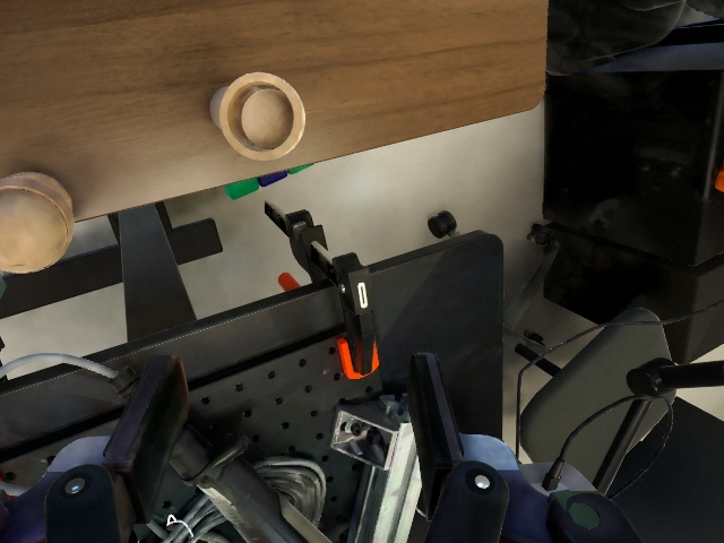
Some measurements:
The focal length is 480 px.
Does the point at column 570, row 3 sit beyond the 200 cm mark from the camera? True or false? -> false
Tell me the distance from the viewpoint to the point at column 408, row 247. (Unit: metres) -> 1.291
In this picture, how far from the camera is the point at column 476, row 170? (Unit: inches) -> 51.4
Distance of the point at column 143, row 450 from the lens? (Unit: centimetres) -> 10.7
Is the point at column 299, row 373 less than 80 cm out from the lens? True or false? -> true
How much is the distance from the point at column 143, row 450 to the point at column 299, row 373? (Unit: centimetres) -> 26.5
